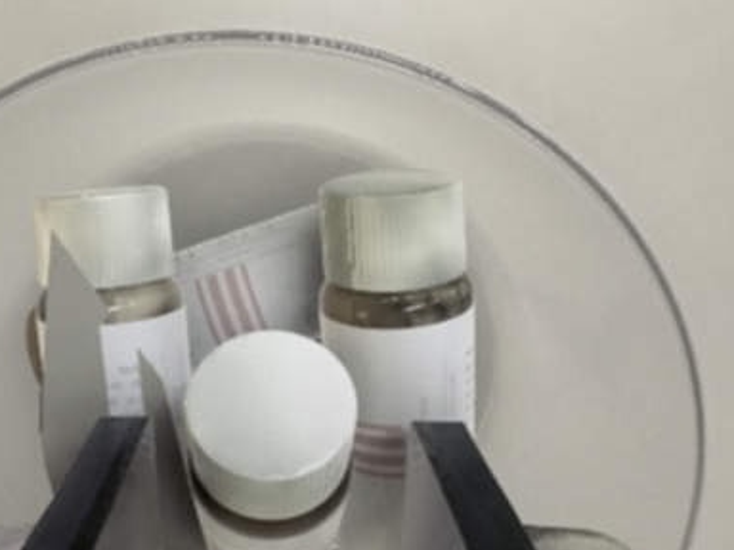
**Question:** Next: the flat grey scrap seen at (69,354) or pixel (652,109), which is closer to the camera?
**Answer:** The flat grey scrap seen at (69,354)

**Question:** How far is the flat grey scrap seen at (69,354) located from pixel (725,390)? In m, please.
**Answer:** Roughly 0.149 meters

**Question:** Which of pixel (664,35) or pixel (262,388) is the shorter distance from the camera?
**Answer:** Pixel (262,388)

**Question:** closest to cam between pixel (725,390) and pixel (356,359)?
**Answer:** Pixel (356,359)

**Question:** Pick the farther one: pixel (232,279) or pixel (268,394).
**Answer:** Pixel (232,279)

